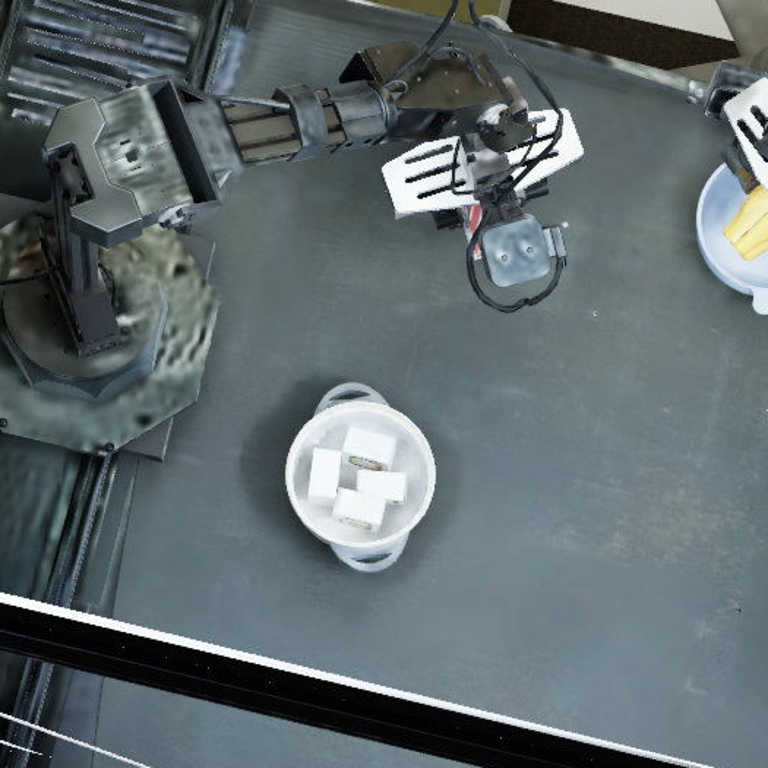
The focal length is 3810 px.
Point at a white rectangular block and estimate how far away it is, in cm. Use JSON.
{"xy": [345, 508], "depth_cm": 302.1}
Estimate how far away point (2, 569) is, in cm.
305.9
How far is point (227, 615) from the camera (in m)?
3.04
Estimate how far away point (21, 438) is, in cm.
304.4
